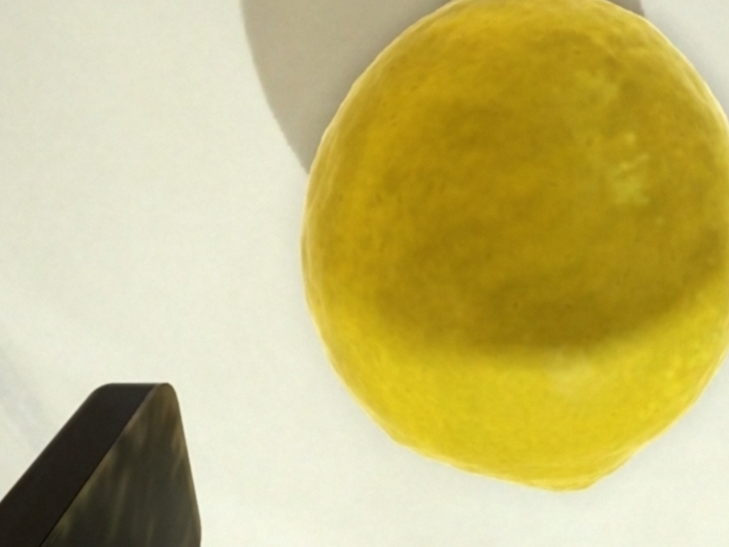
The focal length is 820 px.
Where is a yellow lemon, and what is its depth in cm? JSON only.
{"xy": [509, 260], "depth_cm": 9.6}
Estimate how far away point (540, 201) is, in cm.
9.5
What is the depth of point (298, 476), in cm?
19.1
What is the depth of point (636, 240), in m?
0.10
